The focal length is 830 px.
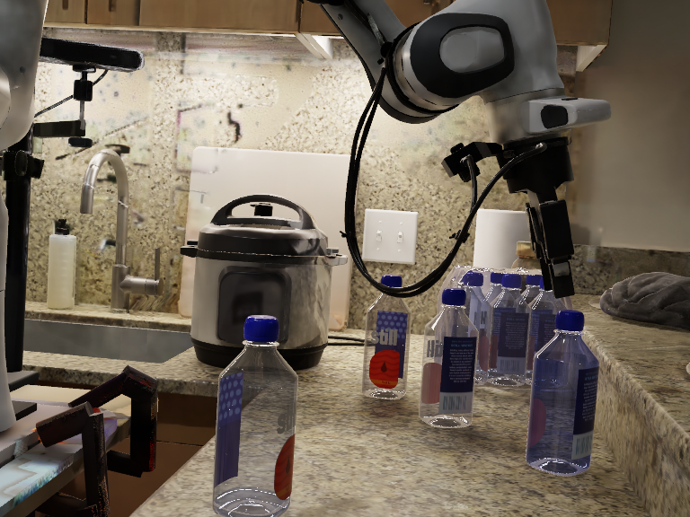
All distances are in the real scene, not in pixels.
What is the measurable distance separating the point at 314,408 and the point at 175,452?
29.1 cm

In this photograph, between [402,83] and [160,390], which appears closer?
[402,83]

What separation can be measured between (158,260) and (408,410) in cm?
86.0

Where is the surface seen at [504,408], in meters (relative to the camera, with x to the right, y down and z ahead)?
(0.231, 0.218, 1.200)

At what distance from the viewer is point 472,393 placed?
1.08m

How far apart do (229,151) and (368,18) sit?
3.051 feet

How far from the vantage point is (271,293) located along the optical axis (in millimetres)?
1296

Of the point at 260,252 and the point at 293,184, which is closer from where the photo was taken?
the point at 260,252

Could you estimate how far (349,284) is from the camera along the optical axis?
176.7 cm

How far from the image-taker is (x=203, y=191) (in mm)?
1822

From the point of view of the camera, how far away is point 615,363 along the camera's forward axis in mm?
994

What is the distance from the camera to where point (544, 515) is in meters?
0.79

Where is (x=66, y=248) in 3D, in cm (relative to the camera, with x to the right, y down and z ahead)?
(-61.2, -2.3, 181.4)

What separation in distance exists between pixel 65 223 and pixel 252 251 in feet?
2.34

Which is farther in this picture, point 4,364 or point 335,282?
point 335,282

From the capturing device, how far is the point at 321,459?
3.017 feet

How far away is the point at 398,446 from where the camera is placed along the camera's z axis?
3.230ft
